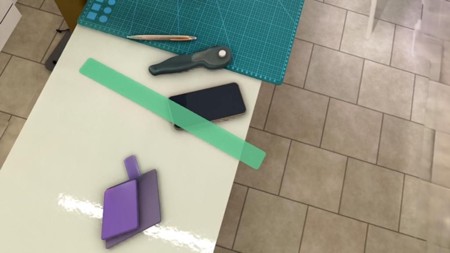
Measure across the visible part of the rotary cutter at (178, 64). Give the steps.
Actual size ≈ 17.1 cm
Edges: (149, 70), (231, 54)
Size in pixels = √((231 − 149)² + (70 − 54)²) = 84 px
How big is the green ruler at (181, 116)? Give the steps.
Actual size ≈ 40.5 cm
Edges: (84, 63), (262, 161)
Size in pixels = √((262 − 84)² + (161 − 63)²) = 203 px
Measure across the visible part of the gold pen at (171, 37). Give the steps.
Actual size ≈ 13.8 cm
Edges: (129, 37), (196, 37)
Size in pixels = 196 − 129 = 67 px
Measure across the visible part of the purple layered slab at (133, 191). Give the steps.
Actual size ≈ 13.7 cm
Edges: (130, 237), (136, 159)
Size in pixels = √((136 − 130)² + (237 − 159)²) = 78 px
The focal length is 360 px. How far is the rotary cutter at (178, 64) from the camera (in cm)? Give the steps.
Depth = focal length × actual size / size in pixels = 360 × 17.1 / 84 = 73.3 cm
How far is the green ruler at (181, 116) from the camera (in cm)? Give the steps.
Depth = focal length × actual size / size in pixels = 360 × 40.5 / 203 = 71.8 cm
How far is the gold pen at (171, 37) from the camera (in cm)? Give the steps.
Depth = focal length × actual size / size in pixels = 360 × 13.8 / 67 = 74.1 cm
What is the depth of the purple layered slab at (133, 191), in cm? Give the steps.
Depth = focal length × actual size / size in pixels = 360 × 13.7 / 78 = 63.2 cm
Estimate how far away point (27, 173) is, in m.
0.64
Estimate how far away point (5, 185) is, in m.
0.63
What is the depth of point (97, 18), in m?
0.76
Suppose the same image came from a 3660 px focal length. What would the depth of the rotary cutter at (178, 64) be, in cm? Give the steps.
Depth = focal length × actual size / size in pixels = 3660 × 17.1 / 84 = 745.1 cm
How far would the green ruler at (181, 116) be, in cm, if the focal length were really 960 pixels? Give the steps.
Depth = focal length × actual size / size in pixels = 960 × 40.5 / 203 = 191.5 cm
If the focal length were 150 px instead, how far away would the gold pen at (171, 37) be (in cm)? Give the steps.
Depth = focal length × actual size / size in pixels = 150 × 13.8 / 67 = 30.9 cm
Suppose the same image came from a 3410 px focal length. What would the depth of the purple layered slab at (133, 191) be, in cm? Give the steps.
Depth = focal length × actual size / size in pixels = 3410 × 13.7 / 78 = 598.9 cm
